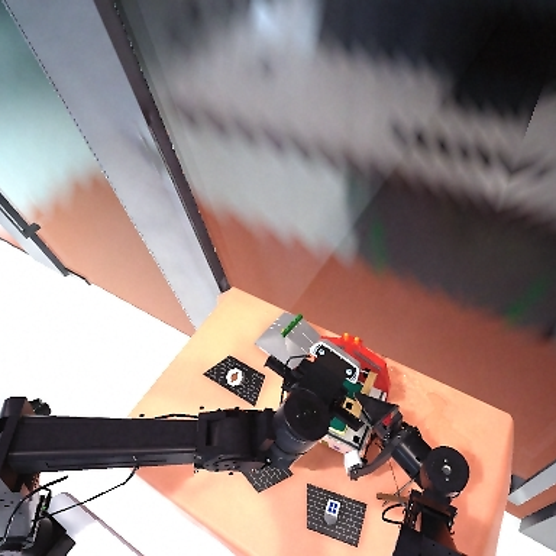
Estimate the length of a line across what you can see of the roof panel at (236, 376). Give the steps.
Physical span ≈ 7.0 cm
Endpoints: (228, 390), (245, 363)
Span in pixels = √((245 − 228)² + (390 − 363)²) = 32 px
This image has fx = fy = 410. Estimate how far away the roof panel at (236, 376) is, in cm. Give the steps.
Depth = focal length × physical span ÷ span in pixels = 410 × 7.0 ÷ 32 = 89.7 cm
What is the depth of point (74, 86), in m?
0.78
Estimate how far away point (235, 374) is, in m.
0.94
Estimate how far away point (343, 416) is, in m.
0.60
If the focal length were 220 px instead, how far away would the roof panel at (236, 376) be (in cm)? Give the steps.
Depth = focal length × physical span ÷ span in pixels = 220 × 7.0 ÷ 32 = 48.1 cm
